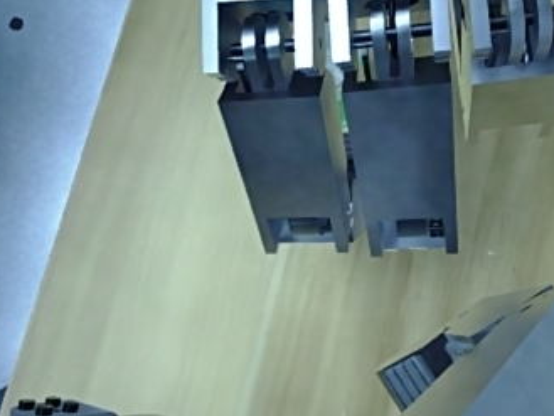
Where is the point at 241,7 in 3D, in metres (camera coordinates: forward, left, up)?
(0.137, 0.008, 0.046)

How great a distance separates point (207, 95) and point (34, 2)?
1.240 feet

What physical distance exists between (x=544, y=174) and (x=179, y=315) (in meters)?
0.181

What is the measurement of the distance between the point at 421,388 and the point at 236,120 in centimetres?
8.6

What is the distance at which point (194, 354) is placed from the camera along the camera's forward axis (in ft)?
0.896

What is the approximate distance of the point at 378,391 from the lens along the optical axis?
26.8 cm

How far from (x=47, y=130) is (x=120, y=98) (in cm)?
30.8

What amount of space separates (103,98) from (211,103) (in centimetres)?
5.0

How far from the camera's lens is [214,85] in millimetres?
287

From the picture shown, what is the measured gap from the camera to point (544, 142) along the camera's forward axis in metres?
0.277

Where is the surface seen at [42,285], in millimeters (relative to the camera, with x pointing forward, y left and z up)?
(280, 103, -34)

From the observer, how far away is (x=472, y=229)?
0.900 ft

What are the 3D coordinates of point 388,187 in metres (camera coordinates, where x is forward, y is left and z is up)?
(0.153, -0.029, 0.005)

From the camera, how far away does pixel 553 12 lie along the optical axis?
12.3 cm

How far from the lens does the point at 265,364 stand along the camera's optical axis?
0.890 feet

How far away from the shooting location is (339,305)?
273 millimetres

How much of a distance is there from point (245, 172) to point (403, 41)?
53mm

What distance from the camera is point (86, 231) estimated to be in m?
0.282
